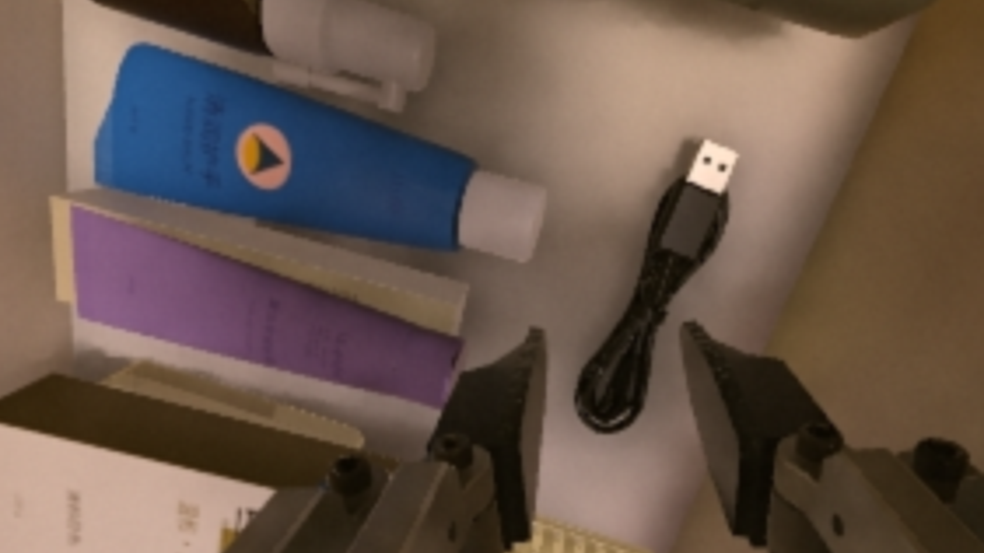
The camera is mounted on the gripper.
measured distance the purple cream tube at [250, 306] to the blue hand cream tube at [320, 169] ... 4 cm.
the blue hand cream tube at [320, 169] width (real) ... 4 cm.
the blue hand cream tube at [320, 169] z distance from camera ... 16 cm.
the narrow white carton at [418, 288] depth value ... 18 cm.
